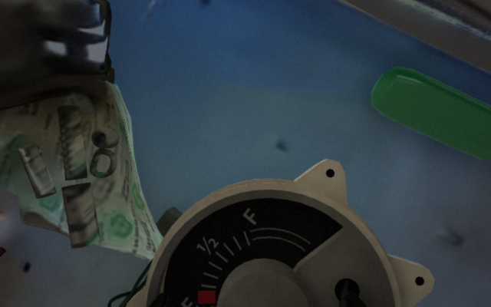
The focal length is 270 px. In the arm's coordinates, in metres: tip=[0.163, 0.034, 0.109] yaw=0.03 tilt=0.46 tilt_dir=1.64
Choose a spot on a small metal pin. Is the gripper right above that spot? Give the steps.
Small metal pin: pixel (35, 173)
Spot straight below the gripper: (256, 283)
Error right in the picture ≈ -0.114 m
Error up in the picture ≈ 0.043 m
Picture right, in the arm's axes = (cos(yaw), sin(yaw)) = (cos(0.03), sin(0.03)) = (1.000, 0.030)
Picture up, in the arm's axes = (-sin(yaw), cos(yaw)) = (-0.030, 1.000)
Move = error right * picture right + error up * picture up = -0.114 * (1.000, 0.030) + 0.043 * (-0.030, 1.000) = (-0.115, 0.040) m
New position = tip + move = (0.163, 0.034) + (-0.115, 0.040) = (0.048, 0.074) m
Length of the move = sqrt((-0.115)^2 + 0.040^2) = 0.122 m
Lined up (within 0.02 m)? 0.122 >= 0.02, so no
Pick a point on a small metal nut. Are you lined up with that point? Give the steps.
Small metal nut: pixel (98, 140)
Spot straight below the gripper: (256, 283)
Error right in the picture ≈ -0.081 m
Error up in the picture ≈ 0.060 m
Picture right, in the arm's axes = (cos(yaw), sin(yaw)) = (cos(0.03), sin(0.03)) = (1.000, 0.030)
Picture up, in the arm's axes = (-sin(yaw), cos(yaw)) = (-0.030, 1.000)
Move = error right * picture right + error up * picture up = -0.081 * (1.000, 0.030) + 0.060 * (-0.030, 1.000) = (-0.083, 0.058) m
New position = tip + move = (0.163, 0.034) + (-0.083, 0.058) = (0.080, 0.092) m
Length of the move = sqrt((-0.083)^2 + 0.058^2) = 0.101 m
Lined up (within 0.02 m)? 0.101 >= 0.02, so no
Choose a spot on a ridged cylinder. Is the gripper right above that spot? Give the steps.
Ridged cylinder: pixel (73, 127)
Spot straight below the gripper: (256, 283)
Error right in the picture ≈ -0.094 m
Error up in the picture ≈ 0.067 m
Picture right, in the arm's axes = (cos(yaw), sin(yaw)) = (cos(0.03), sin(0.03)) = (1.000, 0.030)
Picture up, in the arm's axes = (-sin(yaw), cos(yaw)) = (-0.030, 1.000)
Move = error right * picture right + error up * picture up = -0.094 * (1.000, 0.030) + 0.067 * (-0.030, 1.000) = (-0.096, 0.064) m
New position = tip + move = (0.163, 0.034) + (-0.096, 0.064) = (0.067, 0.098) m
Length of the move = sqrt((-0.096)^2 + 0.064^2) = 0.115 m
Lined up (within 0.02 m)? 0.115 >= 0.02, so no
